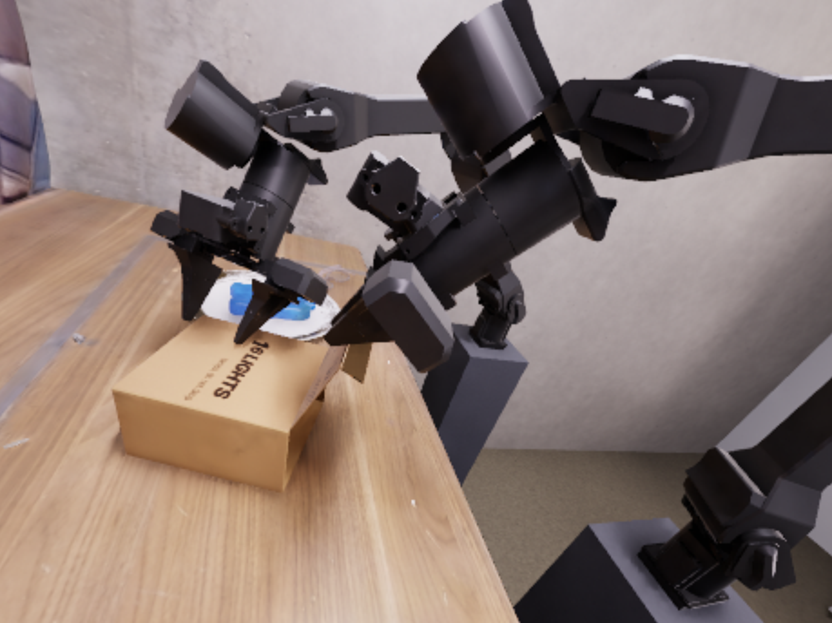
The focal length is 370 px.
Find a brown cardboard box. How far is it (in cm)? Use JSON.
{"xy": [211, 424], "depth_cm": 31.7}
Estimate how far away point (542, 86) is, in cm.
21.4
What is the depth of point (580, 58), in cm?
96.8
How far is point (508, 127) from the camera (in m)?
0.212
